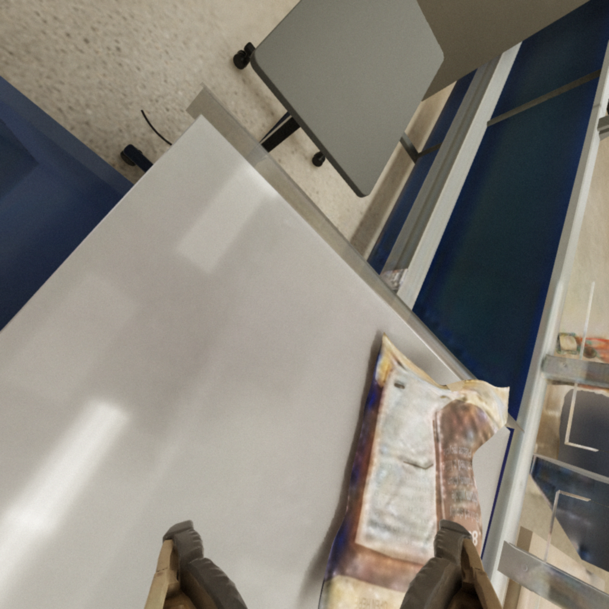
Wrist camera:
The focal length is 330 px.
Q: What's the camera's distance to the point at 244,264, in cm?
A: 26.8 cm
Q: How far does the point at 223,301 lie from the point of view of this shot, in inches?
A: 10.1 in
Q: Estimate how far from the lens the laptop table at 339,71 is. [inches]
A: 26.6 in
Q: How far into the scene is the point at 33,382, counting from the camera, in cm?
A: 18.9 cm
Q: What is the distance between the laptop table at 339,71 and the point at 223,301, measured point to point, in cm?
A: 64.8 cm
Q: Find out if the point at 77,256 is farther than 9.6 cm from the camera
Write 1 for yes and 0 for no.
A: 1
